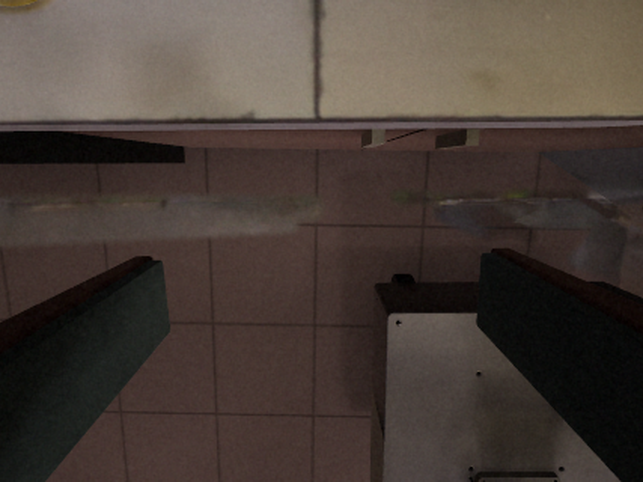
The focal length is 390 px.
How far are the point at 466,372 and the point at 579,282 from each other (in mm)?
781

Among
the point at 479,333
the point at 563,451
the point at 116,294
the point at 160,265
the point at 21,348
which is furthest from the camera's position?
the point at 563,451

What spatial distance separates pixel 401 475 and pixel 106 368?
0.91m

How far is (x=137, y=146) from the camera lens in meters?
0.77

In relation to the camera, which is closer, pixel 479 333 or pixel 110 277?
pixel 110 277

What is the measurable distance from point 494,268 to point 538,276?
13 mm

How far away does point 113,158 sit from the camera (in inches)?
26.68

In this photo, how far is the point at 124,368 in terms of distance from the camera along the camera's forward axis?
76mm

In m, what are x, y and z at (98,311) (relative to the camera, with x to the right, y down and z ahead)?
(-0.039, 0.012, 0.067)

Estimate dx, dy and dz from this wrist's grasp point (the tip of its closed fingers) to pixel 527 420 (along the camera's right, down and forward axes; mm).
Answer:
(420, 356, 680)

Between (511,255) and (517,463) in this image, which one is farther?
(517,463)

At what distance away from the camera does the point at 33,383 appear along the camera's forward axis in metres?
0.05

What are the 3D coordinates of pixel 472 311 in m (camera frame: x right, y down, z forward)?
(0.292, 0.136, 0.752)

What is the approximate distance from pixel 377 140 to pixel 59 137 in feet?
1.49

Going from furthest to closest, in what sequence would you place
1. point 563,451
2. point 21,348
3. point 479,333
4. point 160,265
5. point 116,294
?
point 563,451, point 479,333, point 160,265, point 116,294, point 21,348

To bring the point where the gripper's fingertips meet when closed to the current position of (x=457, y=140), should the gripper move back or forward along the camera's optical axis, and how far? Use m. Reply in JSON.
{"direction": "forward", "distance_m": 0.285}

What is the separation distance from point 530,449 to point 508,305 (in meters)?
0.92

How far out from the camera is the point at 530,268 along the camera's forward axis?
0.261ft

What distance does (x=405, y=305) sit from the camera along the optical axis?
0.79 m

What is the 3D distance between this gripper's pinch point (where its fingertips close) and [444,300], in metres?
0.75

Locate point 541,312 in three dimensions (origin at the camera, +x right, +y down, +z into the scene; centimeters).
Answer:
(4.0, 1.3, 7.0)

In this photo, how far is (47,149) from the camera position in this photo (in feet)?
1.68

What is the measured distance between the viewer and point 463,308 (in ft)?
2.52

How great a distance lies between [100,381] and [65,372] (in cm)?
1.0

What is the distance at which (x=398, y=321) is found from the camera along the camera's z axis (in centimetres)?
76.0

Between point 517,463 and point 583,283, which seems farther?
point 517,463

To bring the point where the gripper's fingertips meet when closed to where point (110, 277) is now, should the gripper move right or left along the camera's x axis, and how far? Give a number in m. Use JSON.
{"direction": "left", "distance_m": 0.043}
